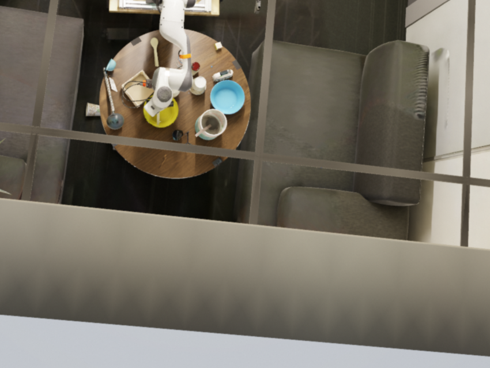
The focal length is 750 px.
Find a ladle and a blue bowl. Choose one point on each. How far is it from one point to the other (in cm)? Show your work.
Ladle: at (116, 121), depth ≈ 370.0 cm
Blue bowl: at (234, 96), depth ≈ 387.6 cm
Gap in the image plane ≈ 59.5 cm
Depth gap = 387.6 − 370.0 = 17.6 cm
Straight-line distance = √(gap in the image plane² + depth gap²) = √(59.5² + 17.6²) = 62.0 cm
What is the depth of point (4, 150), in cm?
429.2
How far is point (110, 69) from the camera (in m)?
3.768
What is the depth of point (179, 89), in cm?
345.6
